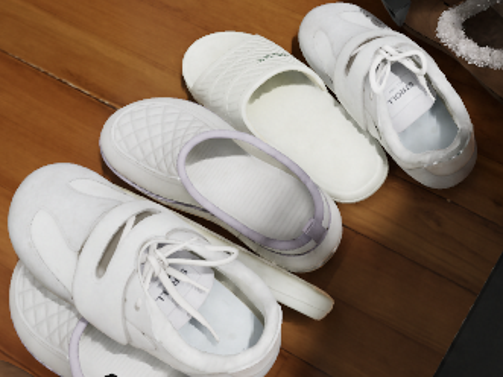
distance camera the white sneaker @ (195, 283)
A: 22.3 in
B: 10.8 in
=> A
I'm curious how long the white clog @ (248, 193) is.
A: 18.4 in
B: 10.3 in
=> B
